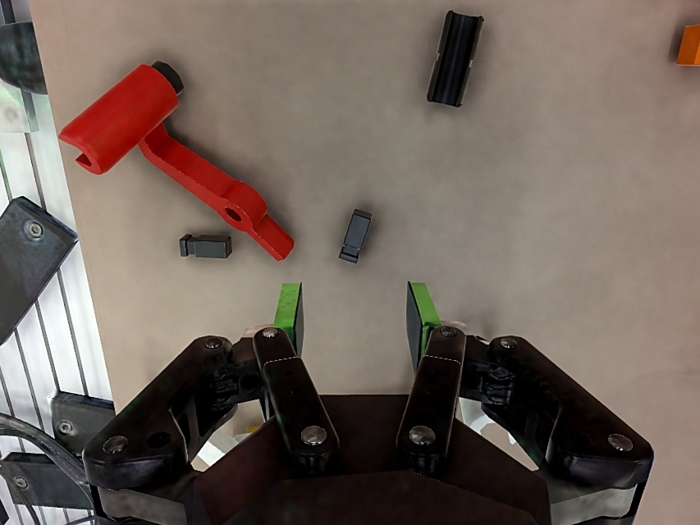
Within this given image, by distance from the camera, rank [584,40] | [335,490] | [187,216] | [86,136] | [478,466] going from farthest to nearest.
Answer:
[187,216] > [584,40] > [86,136] > [478,466] > [335,490]

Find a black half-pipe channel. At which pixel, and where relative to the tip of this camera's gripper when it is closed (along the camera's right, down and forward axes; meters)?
(445, 71), offset (0.045, -0.112, 0.033)

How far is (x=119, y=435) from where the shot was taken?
4.96 inches

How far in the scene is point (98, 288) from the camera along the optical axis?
0.319 metres

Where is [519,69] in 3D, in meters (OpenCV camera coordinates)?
(0.083, -0.095, 0.253)

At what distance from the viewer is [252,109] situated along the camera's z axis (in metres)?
0.271

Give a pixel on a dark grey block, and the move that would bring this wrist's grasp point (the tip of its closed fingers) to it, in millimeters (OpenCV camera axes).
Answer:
(359, 232), offset (3, -34, 58)

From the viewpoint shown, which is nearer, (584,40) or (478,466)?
(478,466)

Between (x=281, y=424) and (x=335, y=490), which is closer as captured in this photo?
(x=335, y=490)

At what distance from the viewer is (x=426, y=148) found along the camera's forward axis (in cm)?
27.0

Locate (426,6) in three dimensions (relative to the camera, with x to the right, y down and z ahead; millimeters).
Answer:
(37, -123, 246)

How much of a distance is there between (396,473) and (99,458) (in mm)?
76

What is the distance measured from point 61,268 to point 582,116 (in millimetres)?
450

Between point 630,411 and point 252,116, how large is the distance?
11.15 inches

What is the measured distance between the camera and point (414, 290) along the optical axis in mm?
205

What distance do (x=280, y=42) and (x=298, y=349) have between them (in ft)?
0.526

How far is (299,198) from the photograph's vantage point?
28.6 centimetres

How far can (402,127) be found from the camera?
0.267 metres

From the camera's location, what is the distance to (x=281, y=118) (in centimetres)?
27.1
